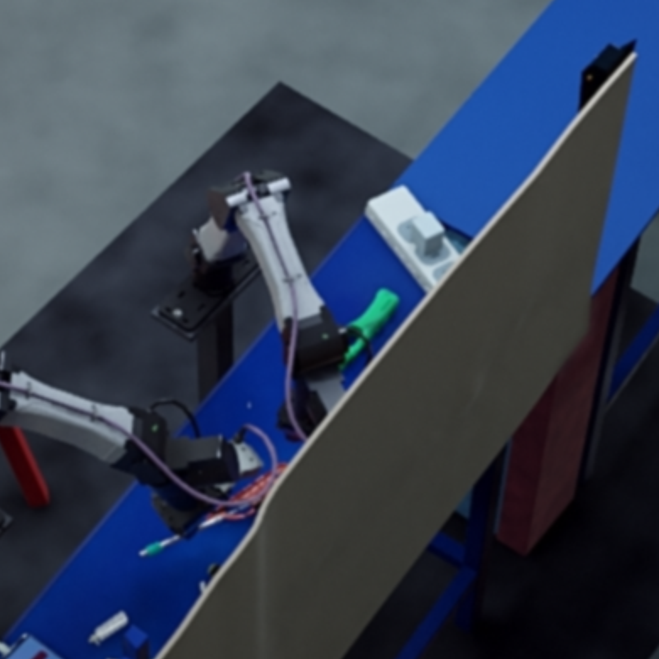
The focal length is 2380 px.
From the camera, how far is the white power strip at pixel x=418, y=255?
(a) 20.2 ft (b) 12.3 ft (c) 7.4 ft
-> (b) 12.3 ft
Tell me how far into the scene the point at x=396, y=524 sits, measured from the camera.
(a) 10.9 ft (b) 6.3 ft (c) 3.6 ft
-> (a) 10.9 ft
Find the distance between the point at x=272, y=247 and the camera.
(a) 41.3 ft (b) 10.7 ft (c) 21.0 ft
-> (b) 10.7 ft
Please report the distance between the lens and the point at x=577, y=637.
(a) 13.9 ft (b) 6.7 ft
-> (a) 13.9 ft
Depth check: is the point at x=577, y=387 in front of the point at x=609, y=112 from the camera's point of view?
(a) No (b) Yes
-> (a) No
